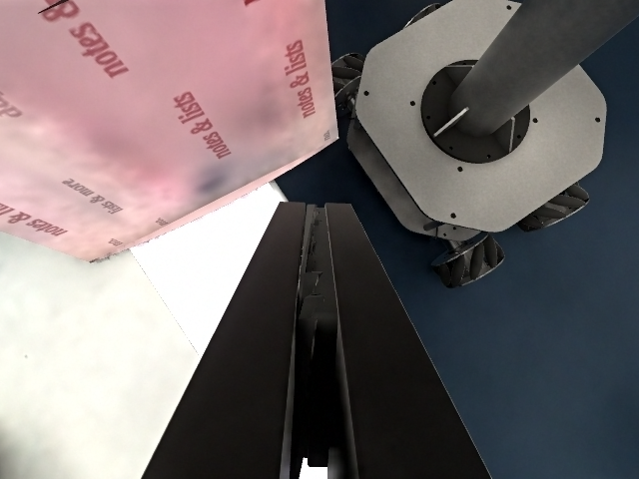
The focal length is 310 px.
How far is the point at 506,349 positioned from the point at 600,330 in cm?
30.7

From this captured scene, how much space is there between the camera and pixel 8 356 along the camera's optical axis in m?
0.225

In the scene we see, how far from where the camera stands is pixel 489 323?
97.3 centimetres

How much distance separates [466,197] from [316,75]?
23.96 inches

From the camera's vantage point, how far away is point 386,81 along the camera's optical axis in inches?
28.74

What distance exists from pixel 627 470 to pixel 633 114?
3.733ft

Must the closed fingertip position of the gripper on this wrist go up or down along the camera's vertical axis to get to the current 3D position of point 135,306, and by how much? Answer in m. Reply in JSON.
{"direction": "down", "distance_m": 0.046}

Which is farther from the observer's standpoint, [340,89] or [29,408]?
[340,89]

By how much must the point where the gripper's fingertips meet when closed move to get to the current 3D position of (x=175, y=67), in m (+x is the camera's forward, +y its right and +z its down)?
(0.061, -0.065, -0.084)

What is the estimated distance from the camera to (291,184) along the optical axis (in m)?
1.011

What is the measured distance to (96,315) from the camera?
23.0 cm

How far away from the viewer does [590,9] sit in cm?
38.8

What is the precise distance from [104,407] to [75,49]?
227 mm

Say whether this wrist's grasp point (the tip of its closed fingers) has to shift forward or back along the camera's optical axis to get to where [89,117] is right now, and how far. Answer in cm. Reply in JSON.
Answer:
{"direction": "forward", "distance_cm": 6.1}

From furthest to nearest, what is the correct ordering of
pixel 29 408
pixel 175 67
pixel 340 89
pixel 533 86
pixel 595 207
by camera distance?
pixel 595 207 > pixel 340 89 > pixel 533 86 > pixel 29 408 > pixel 175 67

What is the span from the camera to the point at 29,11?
0.105 m

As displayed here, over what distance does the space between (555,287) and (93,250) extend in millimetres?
1202

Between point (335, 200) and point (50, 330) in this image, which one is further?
point (335, 200)

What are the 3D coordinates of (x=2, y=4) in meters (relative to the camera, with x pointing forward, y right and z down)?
(0.101, -0.103, -0.076)

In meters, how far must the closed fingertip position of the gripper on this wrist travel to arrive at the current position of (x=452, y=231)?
0.849

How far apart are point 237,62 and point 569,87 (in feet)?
2.966

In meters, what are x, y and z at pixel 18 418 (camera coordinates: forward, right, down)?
(0.220, -0.213, 0.127)

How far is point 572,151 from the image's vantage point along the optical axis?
0.722m

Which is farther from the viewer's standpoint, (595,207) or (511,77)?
(595,207)

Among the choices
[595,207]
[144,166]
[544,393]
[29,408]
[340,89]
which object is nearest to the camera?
[144,166]

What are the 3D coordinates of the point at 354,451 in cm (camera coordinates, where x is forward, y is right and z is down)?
(2.1, 0.2, 1.5)

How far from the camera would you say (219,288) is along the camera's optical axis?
0.236 metres
